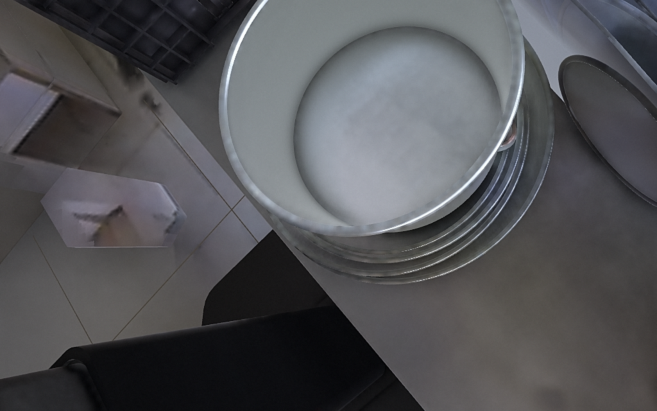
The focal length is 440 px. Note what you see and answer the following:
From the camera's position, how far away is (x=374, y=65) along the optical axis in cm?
29.2

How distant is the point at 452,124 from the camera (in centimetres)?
26.7

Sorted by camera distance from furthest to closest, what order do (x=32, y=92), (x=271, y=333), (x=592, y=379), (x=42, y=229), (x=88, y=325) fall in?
(x=42, y=229) → (x=88, y=325) → (x=32, y=92) → (x=271, y=333) → (x=592, y=379)

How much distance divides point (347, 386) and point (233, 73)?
1.464 ft

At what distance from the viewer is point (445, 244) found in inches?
10.66

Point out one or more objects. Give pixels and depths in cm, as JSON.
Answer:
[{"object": "grey disc", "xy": [621, 141], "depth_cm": 25.2}]

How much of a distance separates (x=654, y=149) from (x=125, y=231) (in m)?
1.30

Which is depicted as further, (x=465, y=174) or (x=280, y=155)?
(x=280, y=155)

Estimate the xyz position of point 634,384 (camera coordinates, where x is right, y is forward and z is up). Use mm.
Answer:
(190, 274, -111)

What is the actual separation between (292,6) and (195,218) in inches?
41.69

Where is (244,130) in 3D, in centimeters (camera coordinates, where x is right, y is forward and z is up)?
(-4.8, 25.2, 4.3)

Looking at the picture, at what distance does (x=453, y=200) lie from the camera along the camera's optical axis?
0.22 m

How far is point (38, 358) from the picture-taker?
1379 mm

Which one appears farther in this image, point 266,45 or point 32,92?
point 32,92

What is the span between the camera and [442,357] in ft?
1.04

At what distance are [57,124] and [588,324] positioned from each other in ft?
4.62

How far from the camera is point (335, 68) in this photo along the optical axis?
0.992 feet

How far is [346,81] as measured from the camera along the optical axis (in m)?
0.30
